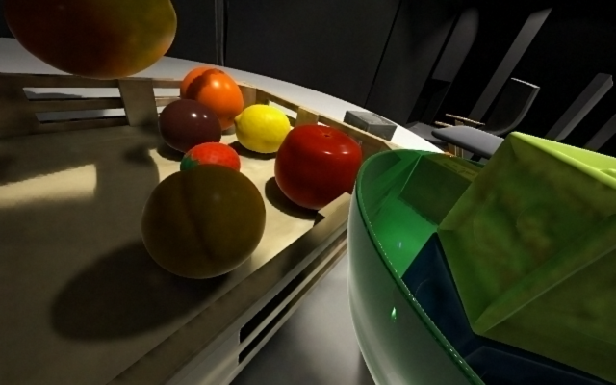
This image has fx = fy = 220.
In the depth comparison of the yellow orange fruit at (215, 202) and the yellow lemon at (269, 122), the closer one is the yellow orange fruit.
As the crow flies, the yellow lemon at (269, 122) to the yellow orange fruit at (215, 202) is 15.2 cm.
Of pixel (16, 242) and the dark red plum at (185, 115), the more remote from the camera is the dark red plum at (185, 115).
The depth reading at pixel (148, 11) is 7.3 cm.
